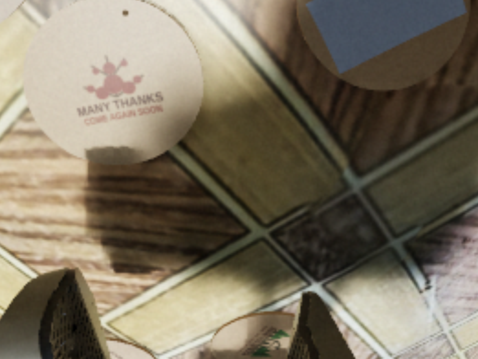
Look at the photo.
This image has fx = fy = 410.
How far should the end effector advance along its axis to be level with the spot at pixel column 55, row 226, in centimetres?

About 3.2 centimeters

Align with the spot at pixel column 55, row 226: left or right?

Left

